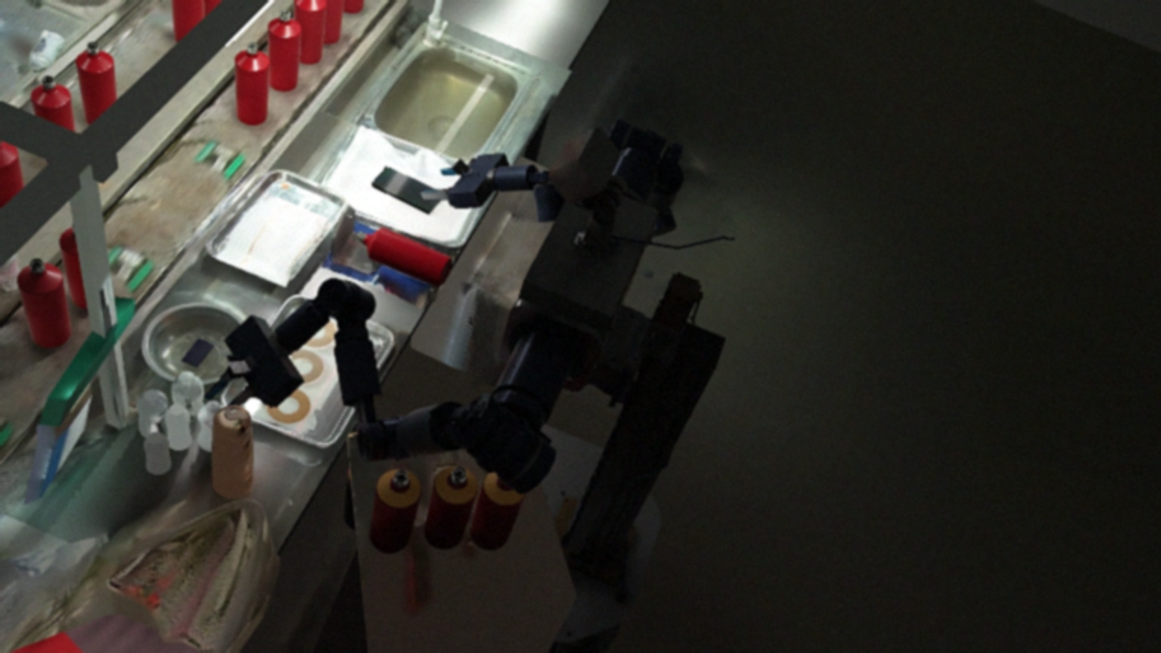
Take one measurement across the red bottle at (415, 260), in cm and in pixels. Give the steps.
Actual span ≈ 22.0 cm
Opposite edges: (356, 235), (448, 274)
Span in pixels = √((448 − 356)² + (274 − 235)²) = 100 px
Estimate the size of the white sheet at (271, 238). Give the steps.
Actual span ≈ 17.1 cm
Opposite edges: (239, 224), (308, 254)
Span in pixels = √((308 − 239)² + (254 − 224)²) = 75 px
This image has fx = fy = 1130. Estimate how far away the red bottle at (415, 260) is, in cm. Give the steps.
Depth = focal length × actual span / span in pixels = 1130 × 22.0 / 100 = 248.6 cm
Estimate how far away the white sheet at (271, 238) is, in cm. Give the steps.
Depth = focal length × actual span / span in pixels = 1130 × 17.1 / 75 = 257.6 cm
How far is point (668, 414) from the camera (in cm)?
219.7
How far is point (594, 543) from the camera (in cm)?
262.8
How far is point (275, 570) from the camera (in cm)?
199.5
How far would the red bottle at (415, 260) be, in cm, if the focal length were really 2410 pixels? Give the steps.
Depth = focal length × actual span / span in pixels = 2410 × 22.0 / 100 = 530.2 cm
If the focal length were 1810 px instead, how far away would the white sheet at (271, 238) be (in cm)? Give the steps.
Depth = focal length × actual span / span in pixels = 1810 × 17.1 / 75 = 412.7 cm
